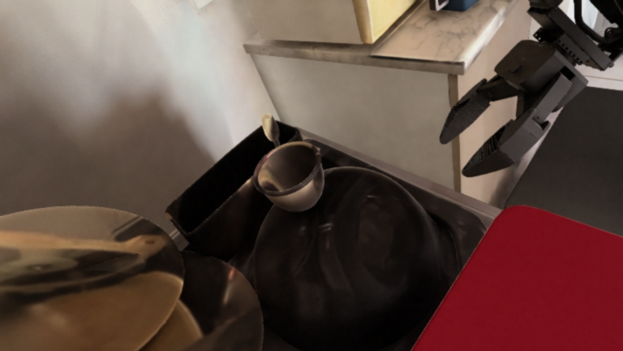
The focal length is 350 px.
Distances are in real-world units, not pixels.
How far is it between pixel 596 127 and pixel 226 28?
3.450 ft

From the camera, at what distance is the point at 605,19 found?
1548 mm

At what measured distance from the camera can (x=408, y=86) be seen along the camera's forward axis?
25.45 inches

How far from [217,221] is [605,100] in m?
1.247

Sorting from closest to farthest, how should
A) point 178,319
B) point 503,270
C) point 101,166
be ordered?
point 503,270 < point 178,319 < point 101,166

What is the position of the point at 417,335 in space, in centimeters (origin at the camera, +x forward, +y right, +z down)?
(27.4, 8.2, 12.3)

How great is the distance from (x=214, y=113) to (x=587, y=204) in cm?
93.8

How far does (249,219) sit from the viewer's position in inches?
15.06

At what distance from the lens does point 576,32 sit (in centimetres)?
36.4

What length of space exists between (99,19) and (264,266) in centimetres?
58.4

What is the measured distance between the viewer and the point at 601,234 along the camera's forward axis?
221 millimetres

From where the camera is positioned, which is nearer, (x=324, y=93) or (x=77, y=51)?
(x=77, y=51)

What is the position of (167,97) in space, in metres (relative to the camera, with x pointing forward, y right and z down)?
(0.760, -0.309, -0.166)

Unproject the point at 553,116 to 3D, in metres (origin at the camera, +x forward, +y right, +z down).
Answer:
(1.476, 1.010, -0.245)

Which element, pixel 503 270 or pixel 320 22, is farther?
pixel 320 22

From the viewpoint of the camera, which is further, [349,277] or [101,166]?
[101,166]

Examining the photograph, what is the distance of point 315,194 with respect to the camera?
30.5 cm

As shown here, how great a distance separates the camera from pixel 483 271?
0.228 meters

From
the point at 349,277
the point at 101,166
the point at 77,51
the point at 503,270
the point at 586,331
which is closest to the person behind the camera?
the point at 586,331

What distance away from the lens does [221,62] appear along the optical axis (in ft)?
2.738

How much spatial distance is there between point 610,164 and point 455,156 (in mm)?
542

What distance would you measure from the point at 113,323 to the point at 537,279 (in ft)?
1.062

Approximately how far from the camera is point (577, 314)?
0.644 feet
